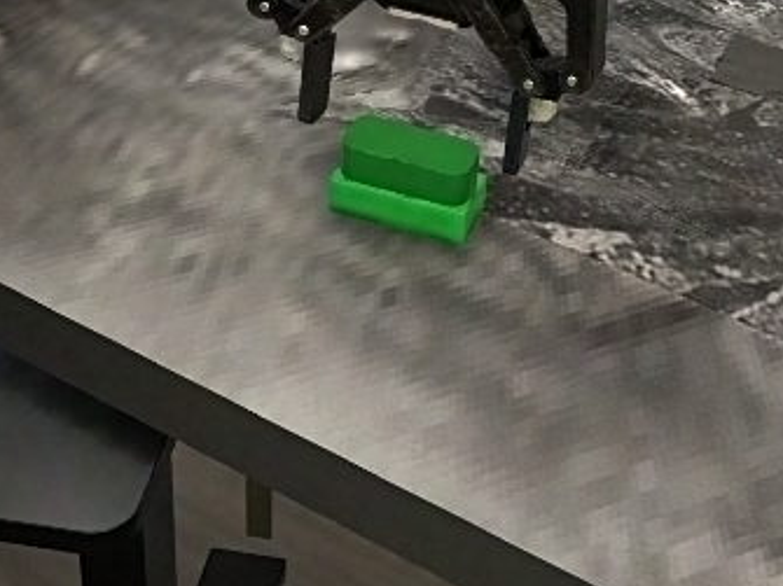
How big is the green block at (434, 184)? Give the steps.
Physical size ≈ 6.5 cm
Opposite edges: (341, 160), (485, 198)
Apparent size = √((485 − 341)² + (198 − 160)²) = 149 px
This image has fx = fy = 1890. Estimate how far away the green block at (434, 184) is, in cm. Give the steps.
Depth = focal length × physical size / apparent size = 1890 × 6.5 / 149 = 82.4 cm
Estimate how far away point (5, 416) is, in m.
0.945
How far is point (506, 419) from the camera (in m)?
0.755
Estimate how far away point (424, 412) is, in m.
0.752
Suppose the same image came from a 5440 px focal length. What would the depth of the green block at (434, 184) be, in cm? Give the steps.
Depth = focal length × physical size / apparent size = 5440 × 6.5 / 149 = 237.3 cm
